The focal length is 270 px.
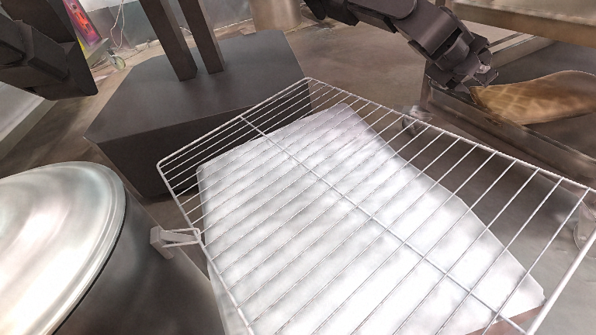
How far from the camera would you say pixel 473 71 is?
470 mm

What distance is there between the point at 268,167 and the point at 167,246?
7.39 inches

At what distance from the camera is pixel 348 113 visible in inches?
20.06

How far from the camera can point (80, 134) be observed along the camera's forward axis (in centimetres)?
126.1

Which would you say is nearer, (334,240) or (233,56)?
(334,240)

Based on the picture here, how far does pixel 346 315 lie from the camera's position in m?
0.27

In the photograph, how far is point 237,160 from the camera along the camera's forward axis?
47.7 centimetres

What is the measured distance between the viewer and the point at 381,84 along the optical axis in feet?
3.67

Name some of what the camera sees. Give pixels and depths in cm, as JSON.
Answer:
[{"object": "wire rack", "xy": [531, 330], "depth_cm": 22.8}, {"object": "white rectangular slab", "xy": [268, 319], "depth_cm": 28.1}]

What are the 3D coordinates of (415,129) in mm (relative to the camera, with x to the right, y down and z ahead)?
(367, -118, 831)

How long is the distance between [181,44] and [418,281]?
844mm

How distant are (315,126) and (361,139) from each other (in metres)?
0.10

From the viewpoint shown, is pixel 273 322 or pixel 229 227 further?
pixel 229 227

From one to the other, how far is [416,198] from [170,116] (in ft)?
2.01

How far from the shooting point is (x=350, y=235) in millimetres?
323

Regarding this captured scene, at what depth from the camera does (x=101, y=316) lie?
10.00 inches

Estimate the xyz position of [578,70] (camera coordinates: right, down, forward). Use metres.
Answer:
(0.718, -0.249, 0.681)

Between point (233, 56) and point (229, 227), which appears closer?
point (229, 227)
